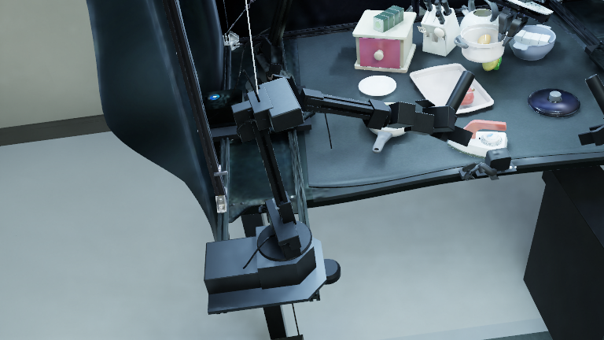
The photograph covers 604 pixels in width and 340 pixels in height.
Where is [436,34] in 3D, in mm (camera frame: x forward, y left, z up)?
(1542, -368, 372)

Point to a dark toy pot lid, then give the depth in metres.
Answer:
(552, 107), 1.347 metres

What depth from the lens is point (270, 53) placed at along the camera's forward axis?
1314 millimetres

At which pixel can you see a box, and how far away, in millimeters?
(376, 53), 1526 millimeters

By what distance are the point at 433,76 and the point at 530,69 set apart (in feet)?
0.842

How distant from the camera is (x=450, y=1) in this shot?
1.772 m

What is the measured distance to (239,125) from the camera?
0.807m

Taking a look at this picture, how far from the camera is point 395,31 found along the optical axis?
151.7 cm

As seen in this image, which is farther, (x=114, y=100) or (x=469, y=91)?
(x=469, y=91)

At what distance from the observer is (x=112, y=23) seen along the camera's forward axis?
80.6cm

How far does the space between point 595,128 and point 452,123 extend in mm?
357

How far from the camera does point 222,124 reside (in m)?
1.408

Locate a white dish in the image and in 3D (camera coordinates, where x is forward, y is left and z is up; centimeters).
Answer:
(372, 84), at (152.4, -19.1, 23.2)

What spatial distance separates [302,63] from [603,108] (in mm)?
850

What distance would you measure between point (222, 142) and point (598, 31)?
1.133m

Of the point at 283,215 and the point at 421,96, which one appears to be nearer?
the point at 283,215

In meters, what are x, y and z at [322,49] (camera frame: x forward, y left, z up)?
(1.708, -0.063, 0.365)

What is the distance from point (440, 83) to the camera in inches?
58.84

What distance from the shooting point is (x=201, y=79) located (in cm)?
144.3

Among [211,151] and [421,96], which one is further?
[421,96]
